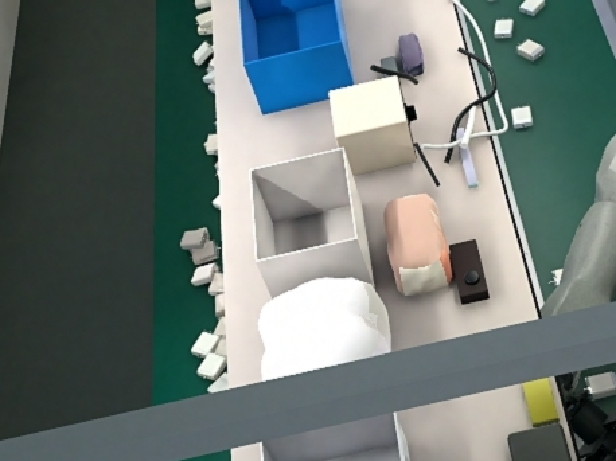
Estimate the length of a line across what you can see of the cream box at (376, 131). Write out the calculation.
True size ≈ 13.6 cm
Endpoints: (365, 83), (385, 169)
Apparent size = √((385 − 365)² + (169 − 83)²) = 88 px
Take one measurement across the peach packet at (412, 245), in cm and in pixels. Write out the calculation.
True size ≈ 8.2 cm
Endpoints: (387, 251), (445, 238)
Apparent size = √((445 − 387)² + (251 − 238)²) = 59 px
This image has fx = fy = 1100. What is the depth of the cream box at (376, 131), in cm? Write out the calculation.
Distance from the camera = focal length × true size ÷ apparent size = 1100 × 13.6 ÷ 88 = 170.0 cm
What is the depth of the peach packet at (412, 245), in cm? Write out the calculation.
Distance from the camera = focal length × true size ÷ apparent size = 1100 × 8.2 ÷ 59 = 152.9 cm
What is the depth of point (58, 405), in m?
3.071
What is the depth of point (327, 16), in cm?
195.5
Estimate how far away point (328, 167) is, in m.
1.600
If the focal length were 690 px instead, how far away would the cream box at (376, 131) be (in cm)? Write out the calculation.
Distance from the camera = focal length × true size ÷ apparent size = 690 × 13.6 ÷ 88 = 106.6 cm
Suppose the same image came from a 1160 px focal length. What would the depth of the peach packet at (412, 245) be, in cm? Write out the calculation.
Distance from the camera = focal length × true size ÷ apparent size = 1160 × 8.2 ÷ 59 = 161.2 cm
